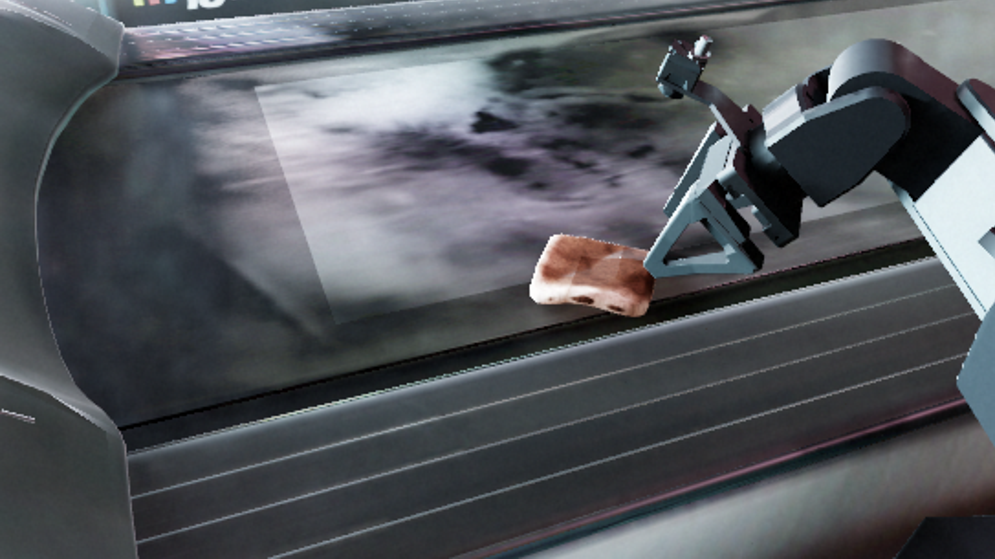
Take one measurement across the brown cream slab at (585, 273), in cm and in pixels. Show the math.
Actual size ≈ 9.0 cm
Endpoints: (537, 266), (653, 283)
Size in the image = √((653 - 537)² + (283 - 266)²) = 117 px
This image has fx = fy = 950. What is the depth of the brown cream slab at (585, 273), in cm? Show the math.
Distance = focal length · actual size / size in the image = 950 · 9.0 / 117 = 73.1 cm
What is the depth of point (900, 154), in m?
0.57
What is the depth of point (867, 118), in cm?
55.4
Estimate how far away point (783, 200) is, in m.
0.61
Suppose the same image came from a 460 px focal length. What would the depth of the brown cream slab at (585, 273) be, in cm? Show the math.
Distance = focal length · actual size / size in the image = 460 · 9.0 / 117 = 35.4 cm
